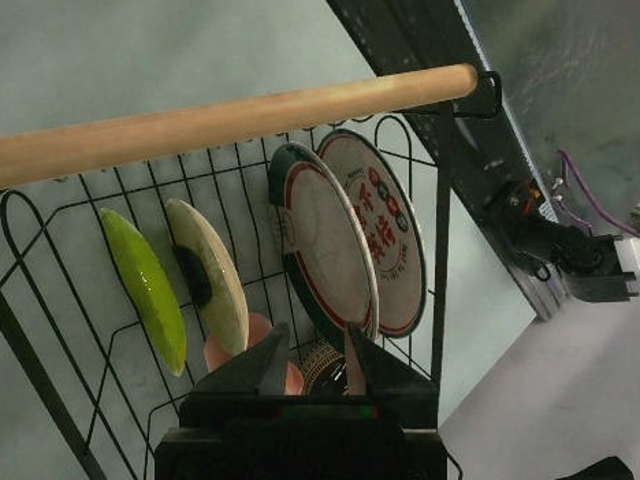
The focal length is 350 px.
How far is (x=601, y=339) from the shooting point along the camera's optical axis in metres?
0.70

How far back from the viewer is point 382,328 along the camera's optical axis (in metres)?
0.34

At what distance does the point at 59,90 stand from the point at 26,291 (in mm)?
186

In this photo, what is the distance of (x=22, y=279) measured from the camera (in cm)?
32.3

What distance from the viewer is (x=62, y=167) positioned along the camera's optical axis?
132 millimetres

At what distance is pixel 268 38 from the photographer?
0.33 metres

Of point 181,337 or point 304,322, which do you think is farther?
point 304,322

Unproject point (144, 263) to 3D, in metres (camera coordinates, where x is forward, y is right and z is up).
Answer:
(0.240, -0.119, -0.015)

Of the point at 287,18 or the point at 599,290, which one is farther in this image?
the point at 599,290

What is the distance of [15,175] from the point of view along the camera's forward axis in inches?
5.00

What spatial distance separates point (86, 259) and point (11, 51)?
18.1cm

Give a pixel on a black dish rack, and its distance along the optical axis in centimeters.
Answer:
(134, 134), 13.7 centimeters

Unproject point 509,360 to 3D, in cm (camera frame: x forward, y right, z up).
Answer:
(78.5, 41.3, -25.9)

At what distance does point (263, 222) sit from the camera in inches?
15.76

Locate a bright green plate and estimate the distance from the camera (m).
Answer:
(140, 253), 0.242 m

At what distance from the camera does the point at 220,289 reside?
0.33 metres

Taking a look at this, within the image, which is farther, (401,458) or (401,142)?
(401,142)

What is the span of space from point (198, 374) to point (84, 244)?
8.31 inches

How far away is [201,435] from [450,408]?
76.1 centimetres
